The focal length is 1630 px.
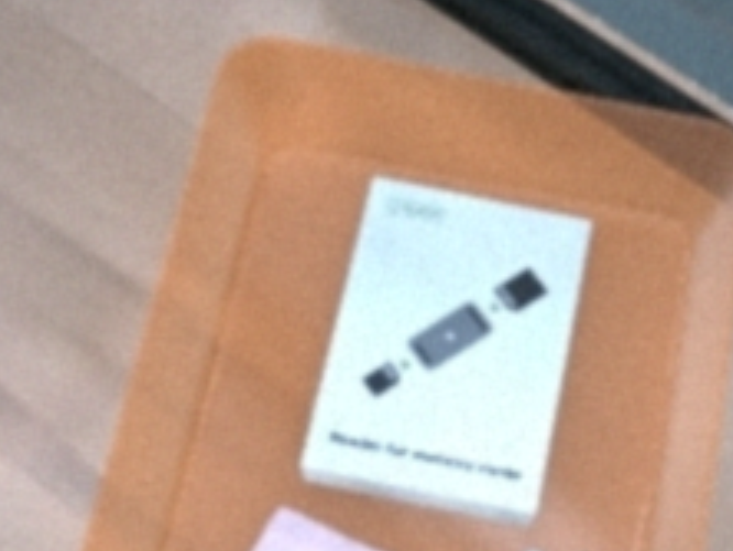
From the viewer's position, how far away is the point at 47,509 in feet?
1.866

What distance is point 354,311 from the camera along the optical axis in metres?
0.578

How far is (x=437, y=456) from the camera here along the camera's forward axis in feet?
1.822

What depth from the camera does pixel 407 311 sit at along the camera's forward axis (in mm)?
578

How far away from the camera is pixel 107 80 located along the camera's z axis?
2.103 ft

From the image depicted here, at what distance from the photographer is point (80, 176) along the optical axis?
624 millimetres

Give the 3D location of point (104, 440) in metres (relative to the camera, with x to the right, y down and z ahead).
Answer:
(-0.091, 0.058, 0.579)

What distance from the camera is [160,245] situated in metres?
0.611

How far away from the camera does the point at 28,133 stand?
0.631 metres

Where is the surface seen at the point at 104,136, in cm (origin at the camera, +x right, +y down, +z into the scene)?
(-9.8, -5.1, 63.1)

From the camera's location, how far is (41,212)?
0.617 metres
